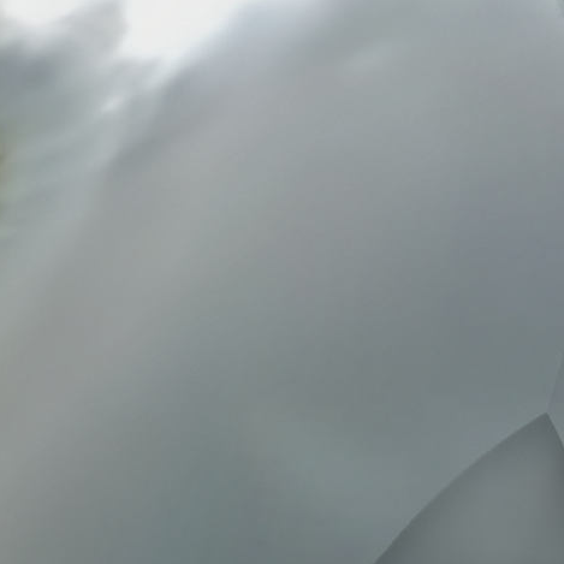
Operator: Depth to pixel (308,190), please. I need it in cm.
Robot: I'd estimate 5.4 cm.
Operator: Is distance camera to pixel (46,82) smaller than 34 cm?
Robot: yes
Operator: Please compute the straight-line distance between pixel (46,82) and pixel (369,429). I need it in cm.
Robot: About 16.9 cm, straight-line.
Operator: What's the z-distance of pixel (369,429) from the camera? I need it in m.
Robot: Roughly 0.021 m.
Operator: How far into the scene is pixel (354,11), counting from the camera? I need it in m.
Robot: Estimated at 0.085 m.
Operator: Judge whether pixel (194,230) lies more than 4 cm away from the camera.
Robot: yes
